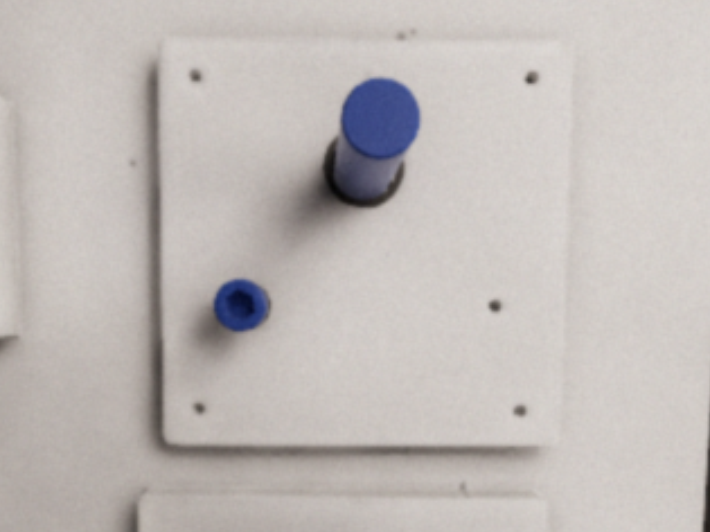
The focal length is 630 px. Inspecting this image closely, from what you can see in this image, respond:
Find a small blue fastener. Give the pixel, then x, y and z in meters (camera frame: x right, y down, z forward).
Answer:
[237,300], at (-0.030, 0.010, 0.157)

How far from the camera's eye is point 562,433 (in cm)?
18.4

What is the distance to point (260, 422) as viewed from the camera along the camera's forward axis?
17.0 cm

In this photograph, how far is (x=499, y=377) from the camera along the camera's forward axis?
175 mm

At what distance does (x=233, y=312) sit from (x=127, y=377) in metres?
0.046

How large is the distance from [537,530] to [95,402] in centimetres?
13.3

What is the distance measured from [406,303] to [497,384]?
0.034 metres

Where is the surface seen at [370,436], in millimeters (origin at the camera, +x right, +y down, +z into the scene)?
(4, 49, 172)

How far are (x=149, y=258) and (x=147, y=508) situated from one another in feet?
0.235

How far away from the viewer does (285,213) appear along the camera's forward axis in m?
0.175

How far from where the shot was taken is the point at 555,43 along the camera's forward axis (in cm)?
18.4

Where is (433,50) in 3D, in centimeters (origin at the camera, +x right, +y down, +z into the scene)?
(2.0, -5.5, 18.2)

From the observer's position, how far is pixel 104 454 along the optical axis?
17.4 cm

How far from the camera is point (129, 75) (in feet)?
0.606

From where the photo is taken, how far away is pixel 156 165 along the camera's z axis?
0.183m
